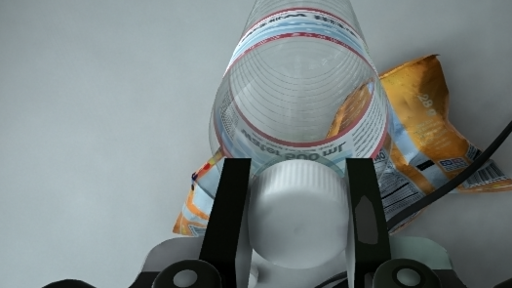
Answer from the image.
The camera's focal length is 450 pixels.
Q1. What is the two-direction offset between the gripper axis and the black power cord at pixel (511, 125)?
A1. Right 150 mm; down 74 mm.

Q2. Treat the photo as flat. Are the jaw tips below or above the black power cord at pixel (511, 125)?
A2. Below.

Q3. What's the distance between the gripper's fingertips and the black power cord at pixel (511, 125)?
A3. About 247 mm.

